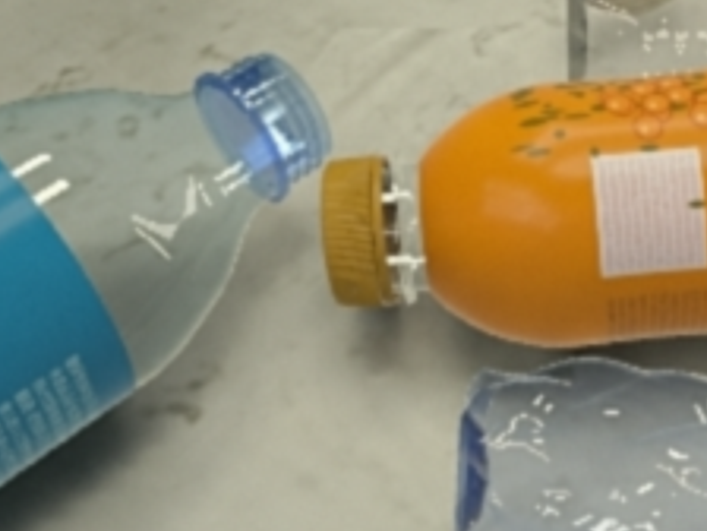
- Between the orange plastic bottle at x=607, y=172 and the spot at pixel x=190, y=516, how far is it? Answer in centimeters. Return JSON.
- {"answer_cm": 12.5}
- Camera distance of the spot at pixel x=430, y=267? Answer in centimeters. Return JSON.
- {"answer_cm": 31.5}
- distance the spot at pixel x=487, y=77 and the spot at pixel x=314, y=52
Answer in centimeters. Return JSON.
- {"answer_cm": 5.7}
- am i right that the spot at pixel x=314, y=52 is further from camera than the orange plastic bottle at x=607, y=172
Return JSON.
- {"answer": true}
- Distance between the spot at pixel x=430, y=267 and the spot at pixel x=317, y=469 please
Answer in centimeters. Return JSON.
- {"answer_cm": 5.6}
- Work out which of the spot at pixel x=190, y=516 and the spot at pixel x=487, y=77 is closer to the camera. Return JSON.
- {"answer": "spot at pixel x=190, y=516"}
- How far away from the viewer does the spot at pixel x=121, y=20 sit? Answer in centimeters. Return JSON.
- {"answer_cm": 45.1}
